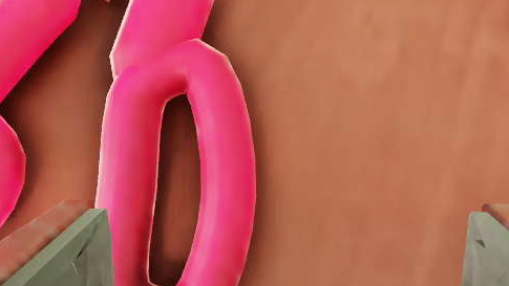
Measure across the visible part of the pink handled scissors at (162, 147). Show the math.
Actual size ≈ 3.5 cm
Endpoints: (100, 142), (254, 155)
Apparent size = √((254 − 100)² + (155 − 142)²) = 155 px
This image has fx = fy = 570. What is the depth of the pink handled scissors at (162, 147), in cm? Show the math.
Depth = focal length × actual size / apparent size = 570 × 3.5 / 155 = 12.9 cm
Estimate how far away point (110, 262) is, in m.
0.077
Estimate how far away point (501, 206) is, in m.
0.075
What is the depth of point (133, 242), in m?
0.127
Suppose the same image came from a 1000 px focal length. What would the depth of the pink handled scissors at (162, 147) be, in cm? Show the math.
Depth = focal length × actual size / apparent size = 1000 × 3.5 / 155 = 22.6 cm
